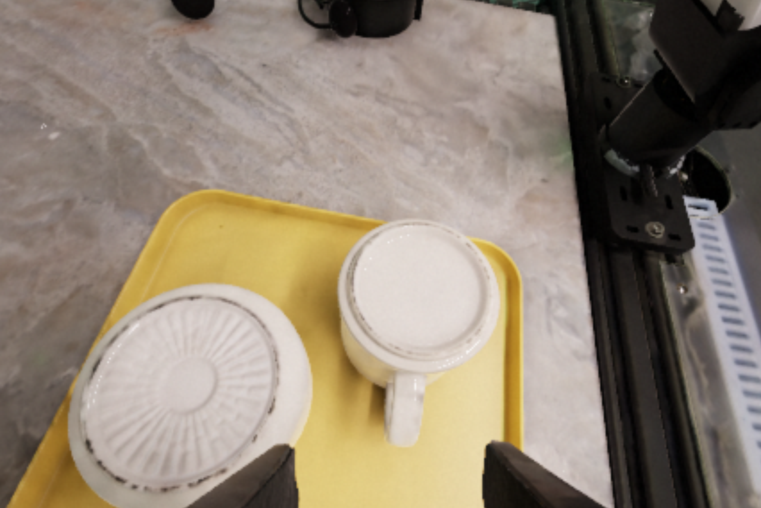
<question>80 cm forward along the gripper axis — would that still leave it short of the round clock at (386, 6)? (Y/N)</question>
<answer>N</answer>
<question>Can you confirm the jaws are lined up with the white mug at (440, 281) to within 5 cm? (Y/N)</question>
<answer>Y</answer>
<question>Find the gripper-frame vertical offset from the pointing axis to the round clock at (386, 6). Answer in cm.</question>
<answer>It's 24.1 cm up in the gripper's frame.</answer>
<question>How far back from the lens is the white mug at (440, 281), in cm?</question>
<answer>Roughly 18.3 cm from the viewpoint.</answer>
